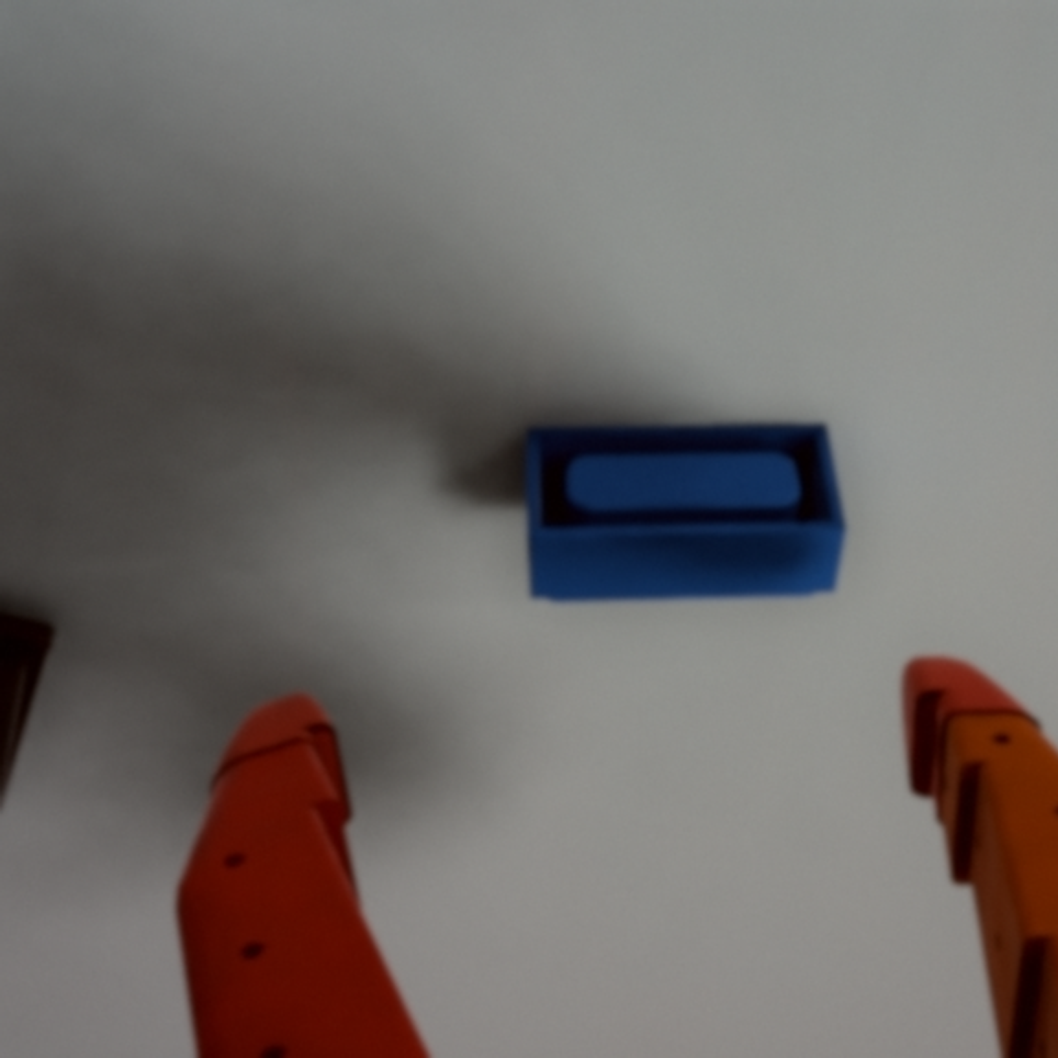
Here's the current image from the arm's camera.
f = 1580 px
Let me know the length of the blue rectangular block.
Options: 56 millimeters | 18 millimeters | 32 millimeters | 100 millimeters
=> 32 millimeters
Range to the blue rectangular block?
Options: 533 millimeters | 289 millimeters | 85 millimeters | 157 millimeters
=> 157 millimeters
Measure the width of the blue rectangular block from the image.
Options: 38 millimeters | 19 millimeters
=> 19 millimeters
